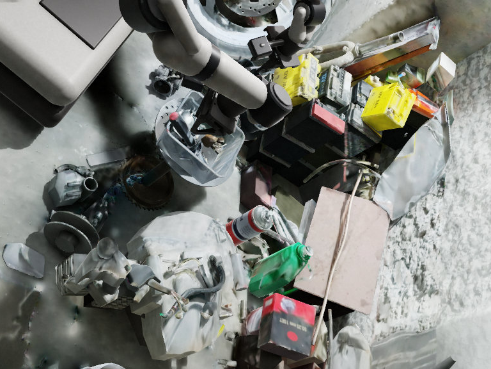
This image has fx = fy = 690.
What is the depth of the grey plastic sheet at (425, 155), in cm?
186.2
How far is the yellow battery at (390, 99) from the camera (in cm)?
180.0
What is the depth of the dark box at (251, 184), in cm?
200.1
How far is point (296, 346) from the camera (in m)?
1.626
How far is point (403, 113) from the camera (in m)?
1.778
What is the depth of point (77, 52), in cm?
149.8
